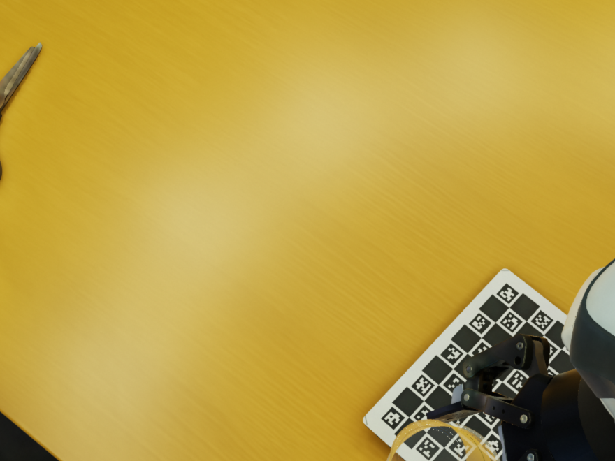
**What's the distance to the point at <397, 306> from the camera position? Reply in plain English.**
92.4 cm, roughly.

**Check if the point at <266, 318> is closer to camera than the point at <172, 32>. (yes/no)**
yes

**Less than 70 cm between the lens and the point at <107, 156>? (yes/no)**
no

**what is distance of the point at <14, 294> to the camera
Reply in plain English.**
Depth: 96.7 cm.

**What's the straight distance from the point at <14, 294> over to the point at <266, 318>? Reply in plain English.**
The distance is about 24.8 cm.

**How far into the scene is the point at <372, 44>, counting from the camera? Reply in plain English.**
Maybe 104.3 cm.

